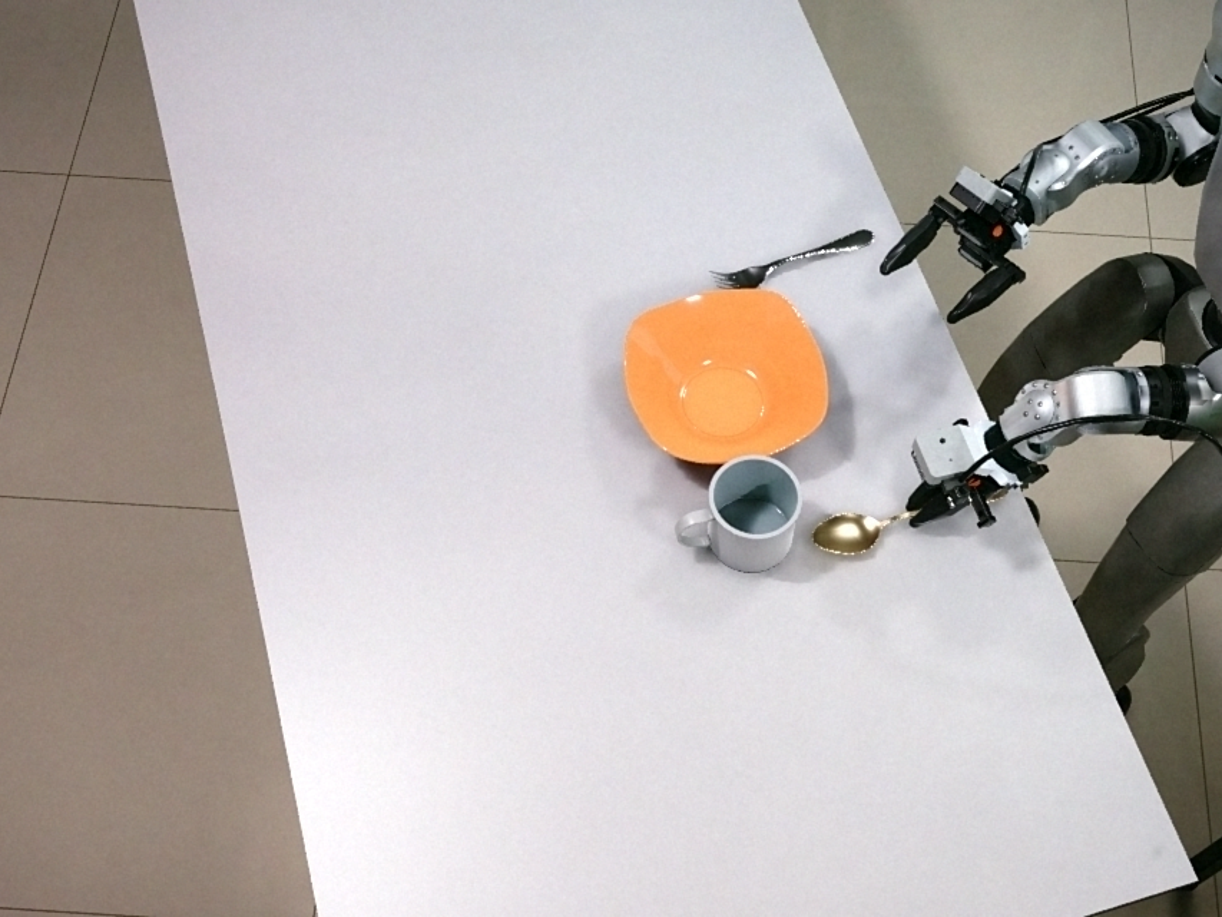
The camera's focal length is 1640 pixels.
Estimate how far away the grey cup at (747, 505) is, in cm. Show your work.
Actual size ≈ 11.2 cm
Opposite edges: (721, 561), (770, 457)
Size in pixels = √((770 - 721)² + (561 - 457)²) = 115 px
Depth = focal length · actual size / size in pixels = 1640 · 11.2 / 115 = 159.7 cm
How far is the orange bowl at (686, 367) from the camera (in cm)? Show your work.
Actual size ≈ 19.5 cm
Opposite edges: (627, 393), (822, 359)
Size in pixels = √((822 - 627)² + (393 - 359)²) = 198 px
Depth = focal length · actual size / size in pixels = 1640 · 19.5 / 198 = 161.5 cm
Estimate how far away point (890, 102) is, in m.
2.81
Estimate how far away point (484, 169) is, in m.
1.79
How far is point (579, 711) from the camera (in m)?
1.50
